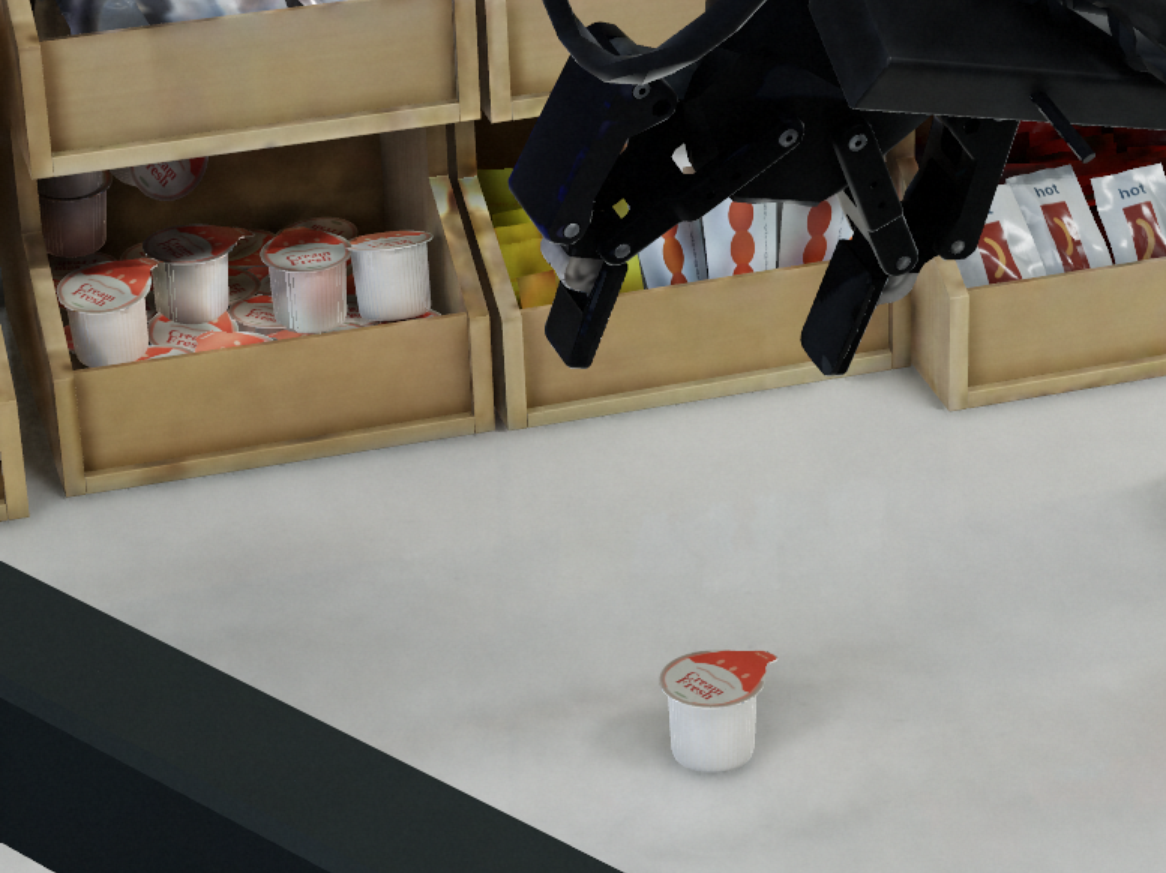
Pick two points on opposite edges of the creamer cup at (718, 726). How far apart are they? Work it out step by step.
Actual size ≈ 4.2 cm
Endpoints: (718, 649), (718, 772)
Size in pixels = 772 - 649 = 123 px
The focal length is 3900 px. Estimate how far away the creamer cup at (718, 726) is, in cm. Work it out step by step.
Depth = focal length · actual size / size in pixels = 3900 · 4.2 / 123 = 133.2 cm
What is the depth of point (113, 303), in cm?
145.4
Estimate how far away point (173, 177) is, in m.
1.523
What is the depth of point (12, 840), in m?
0.550
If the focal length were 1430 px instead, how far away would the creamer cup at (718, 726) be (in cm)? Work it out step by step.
Depth = focal length · actual size / size in pixels = 1430 · 4.2 / 123 = 48.8 cm
